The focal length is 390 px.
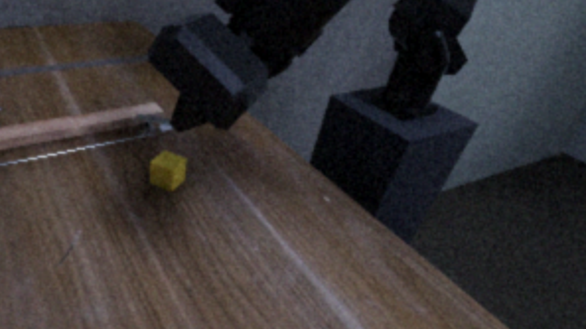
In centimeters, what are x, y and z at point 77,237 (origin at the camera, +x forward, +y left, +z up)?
(27.8, 17.3, -5.9)

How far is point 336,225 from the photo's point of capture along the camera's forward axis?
372mm

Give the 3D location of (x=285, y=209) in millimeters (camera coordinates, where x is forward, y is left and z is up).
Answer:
(373, 14, -43)

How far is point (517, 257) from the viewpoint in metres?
1.874

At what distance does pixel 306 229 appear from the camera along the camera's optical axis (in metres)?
0.358

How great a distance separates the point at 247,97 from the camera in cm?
20.4

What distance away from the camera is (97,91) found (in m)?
0.486

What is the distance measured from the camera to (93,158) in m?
0.365

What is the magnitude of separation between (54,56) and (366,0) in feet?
2.866

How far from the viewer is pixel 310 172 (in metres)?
0.435

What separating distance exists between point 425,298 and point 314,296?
84 mm

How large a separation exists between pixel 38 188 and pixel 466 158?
6.715 feet

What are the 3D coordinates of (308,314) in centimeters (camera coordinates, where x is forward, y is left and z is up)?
(28.4, -0.5, -10.5)

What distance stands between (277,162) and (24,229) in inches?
10.26

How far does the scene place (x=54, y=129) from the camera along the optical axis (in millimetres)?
365

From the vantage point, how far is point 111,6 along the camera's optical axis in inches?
28.77
